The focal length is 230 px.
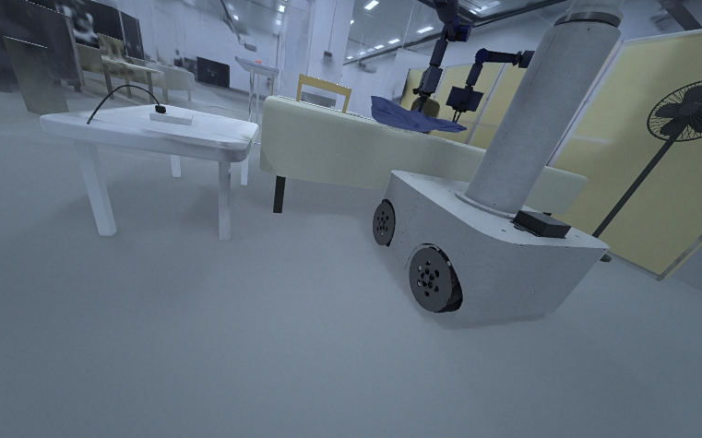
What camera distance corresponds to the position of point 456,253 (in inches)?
23.38

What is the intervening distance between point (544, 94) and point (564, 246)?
407 mm

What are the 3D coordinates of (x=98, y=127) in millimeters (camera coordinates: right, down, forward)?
(-593, -214, 530)

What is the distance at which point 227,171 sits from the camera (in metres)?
0.687

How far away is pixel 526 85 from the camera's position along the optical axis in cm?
64.5

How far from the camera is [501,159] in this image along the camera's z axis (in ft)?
2.283

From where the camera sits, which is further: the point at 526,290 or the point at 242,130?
the point at 242,130

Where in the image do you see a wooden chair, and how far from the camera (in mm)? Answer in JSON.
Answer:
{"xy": [348, 90], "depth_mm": 2010}

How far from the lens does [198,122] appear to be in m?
0.866

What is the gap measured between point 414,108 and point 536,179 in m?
1.894

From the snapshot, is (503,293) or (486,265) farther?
(503,293)

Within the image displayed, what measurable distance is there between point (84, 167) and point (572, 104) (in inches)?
50.83

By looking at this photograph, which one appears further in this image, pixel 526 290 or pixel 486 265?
pixel 526 290

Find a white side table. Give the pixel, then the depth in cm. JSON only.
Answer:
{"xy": [237, 140], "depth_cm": 73.9}

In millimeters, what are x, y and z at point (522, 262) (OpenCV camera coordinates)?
(428, 108, 567)

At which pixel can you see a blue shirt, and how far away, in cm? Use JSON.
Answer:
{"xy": [384, 116], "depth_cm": 113.4}

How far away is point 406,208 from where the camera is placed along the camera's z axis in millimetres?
810

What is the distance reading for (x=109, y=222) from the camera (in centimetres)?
66.6

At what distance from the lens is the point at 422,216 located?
0.727 m

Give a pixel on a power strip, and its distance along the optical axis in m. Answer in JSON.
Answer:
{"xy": [181, 117], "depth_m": 0.752}

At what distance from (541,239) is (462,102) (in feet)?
2.720
